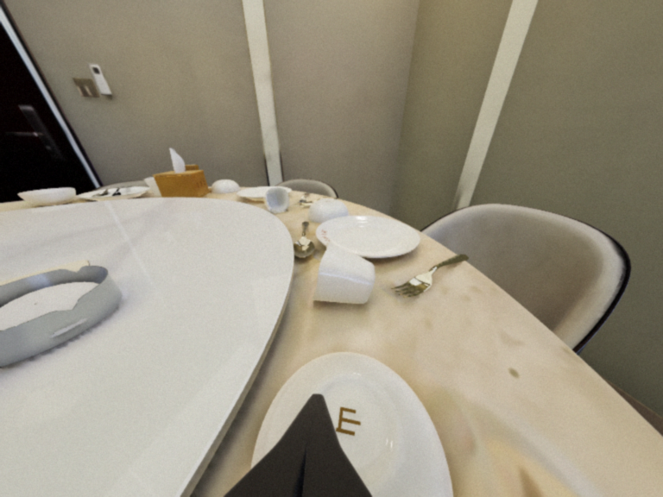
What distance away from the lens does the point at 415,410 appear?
0.11 meters

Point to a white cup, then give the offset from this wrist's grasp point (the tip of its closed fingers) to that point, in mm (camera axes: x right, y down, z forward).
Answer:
(346, 285), offset (22, -23, 138)

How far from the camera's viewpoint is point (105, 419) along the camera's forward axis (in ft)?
0.38

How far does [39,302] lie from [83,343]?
6.7cm

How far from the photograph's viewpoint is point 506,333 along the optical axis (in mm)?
202

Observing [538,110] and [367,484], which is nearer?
[367,484]

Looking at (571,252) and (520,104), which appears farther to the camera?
(520,104)

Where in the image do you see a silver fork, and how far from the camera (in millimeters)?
(425, 281), 272 millimeters

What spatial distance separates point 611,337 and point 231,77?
2.49 meters

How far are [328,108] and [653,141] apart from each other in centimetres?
166.6

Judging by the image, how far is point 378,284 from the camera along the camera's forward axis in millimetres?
274

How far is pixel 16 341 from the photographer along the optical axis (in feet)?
0.47

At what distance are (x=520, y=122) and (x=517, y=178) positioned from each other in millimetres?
274

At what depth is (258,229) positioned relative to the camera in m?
0.39

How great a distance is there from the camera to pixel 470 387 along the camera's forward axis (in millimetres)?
156

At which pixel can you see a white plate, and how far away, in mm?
(347, 234), 416 mm

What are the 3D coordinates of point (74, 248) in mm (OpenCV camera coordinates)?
(-432, 1, 322)

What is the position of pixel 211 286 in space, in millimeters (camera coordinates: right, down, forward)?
(-144, 45, 229)

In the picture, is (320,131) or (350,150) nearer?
(320,131)

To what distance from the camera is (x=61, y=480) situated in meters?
0.10
